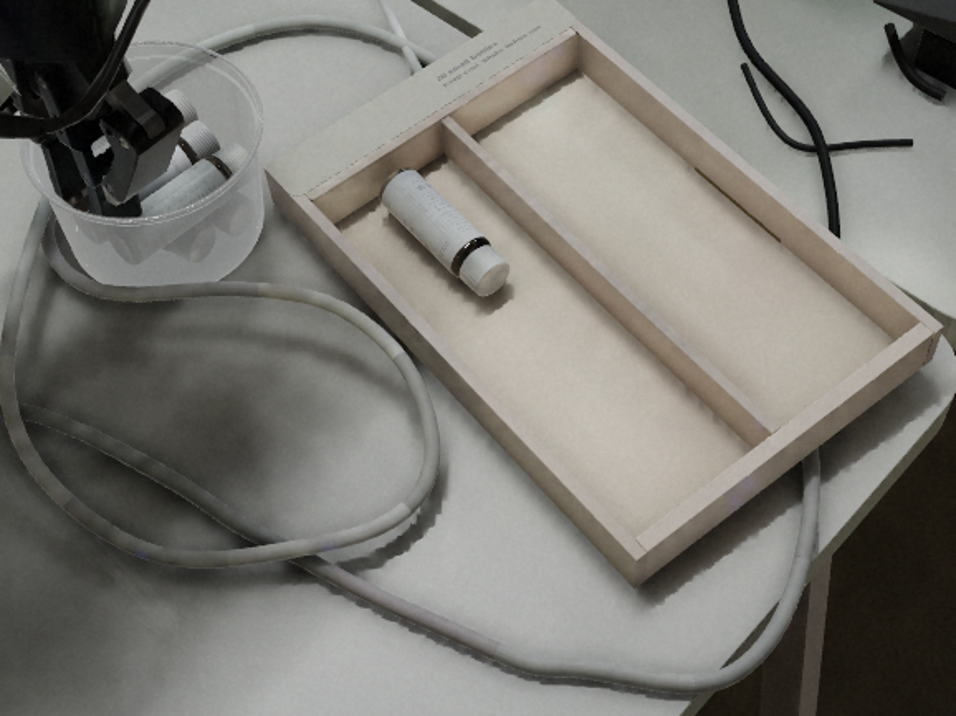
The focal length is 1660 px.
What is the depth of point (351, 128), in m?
0.843
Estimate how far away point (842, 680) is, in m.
1.451
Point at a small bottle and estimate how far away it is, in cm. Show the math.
Pixel: (425, 214)
Edges: (388, 176), (500, 287)
Apparent size = √((500 - 388)² + (287 - 176)²) = 158 px
Actual size ≈ 8.0 cm
Distance = focal length × actual size / apparent size = 1660 × 8.0 / 158 = 84.1 cm
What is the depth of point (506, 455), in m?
0.759
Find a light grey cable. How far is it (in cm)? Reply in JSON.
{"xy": [803, 569], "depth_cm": 71.1}
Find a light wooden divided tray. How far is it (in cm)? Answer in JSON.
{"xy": [587, 381], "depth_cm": 77.6}
